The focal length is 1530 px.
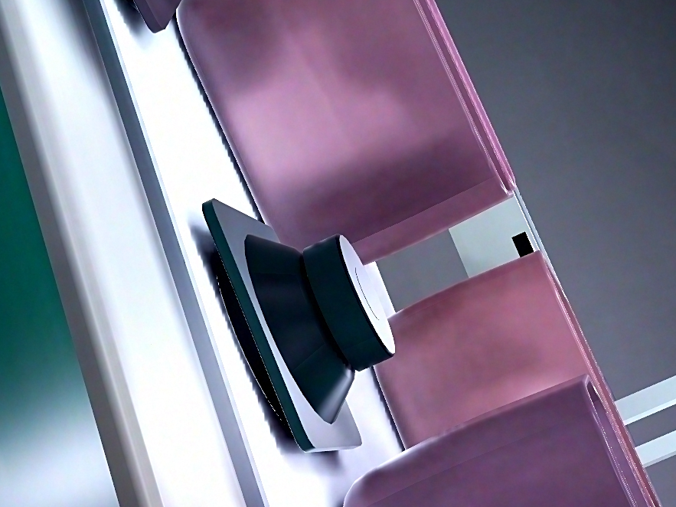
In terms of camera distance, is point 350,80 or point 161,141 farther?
point 350,80

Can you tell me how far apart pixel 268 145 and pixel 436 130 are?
40mm

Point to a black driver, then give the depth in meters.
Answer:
(311, 345), 0.301 meters

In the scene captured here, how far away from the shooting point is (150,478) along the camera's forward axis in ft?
0.714

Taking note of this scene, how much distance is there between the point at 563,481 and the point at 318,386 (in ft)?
0.168

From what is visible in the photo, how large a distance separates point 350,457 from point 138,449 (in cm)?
13.9

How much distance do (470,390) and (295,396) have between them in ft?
0.436

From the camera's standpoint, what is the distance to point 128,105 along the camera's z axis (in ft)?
0.988

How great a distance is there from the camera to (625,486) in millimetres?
290

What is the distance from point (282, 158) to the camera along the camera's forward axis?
1.199 feet

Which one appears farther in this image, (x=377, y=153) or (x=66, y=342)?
(x=377, y=153)

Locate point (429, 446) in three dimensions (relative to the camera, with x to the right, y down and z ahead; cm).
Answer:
(1.9, 3.9, 31.1)

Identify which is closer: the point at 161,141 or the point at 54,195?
the point at 54,195

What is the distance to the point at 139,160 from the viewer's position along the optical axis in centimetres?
29.1

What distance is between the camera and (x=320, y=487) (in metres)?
0.311

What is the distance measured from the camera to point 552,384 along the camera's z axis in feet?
1.357

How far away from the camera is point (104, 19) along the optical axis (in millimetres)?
314

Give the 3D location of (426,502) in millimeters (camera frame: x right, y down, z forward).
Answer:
(17, 49, 298)
